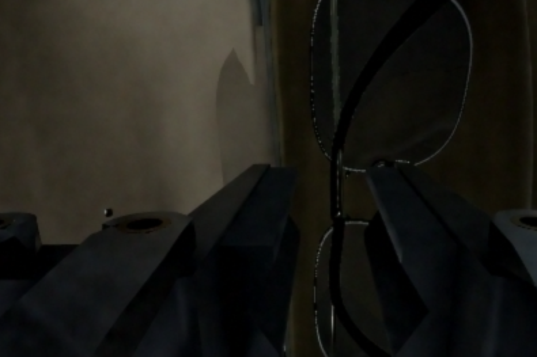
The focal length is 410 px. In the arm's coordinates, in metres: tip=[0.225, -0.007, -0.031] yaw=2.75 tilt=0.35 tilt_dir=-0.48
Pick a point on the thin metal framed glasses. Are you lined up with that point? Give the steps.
Thin metal framed glasses: pixel (381, 98)
Spot straight below the gripper: (337, 203)
Error right in the picture ~ 0.006 m
Error up in the picture ~ 0.027 m
Picture right, in the arm's axes = (cos(yaw), sin(yaw)) = (cos(2.75), sin(2.75)) = (-0.924, 0.382)
Picture up, in the arm's axes = (-sin(yaw), cos(yaw)) = (-0.382, -0.924)
Move = error right * picture right + error up * picture up = 0.006 * (-0.924, 0.382) + 0.027 * (-0.382, -0.924) = (-0.016, -0.023) m
New position = tip + move = (0.225, -0.007) + (-0.016, -0.023) = (0.209, -0.030) m
Distance to move = sqrt((-0.016)**2 + (-0.023)**2) = 0.028 m
Lined up (within 0.02 m)? 0.028 >= 0.02, so no
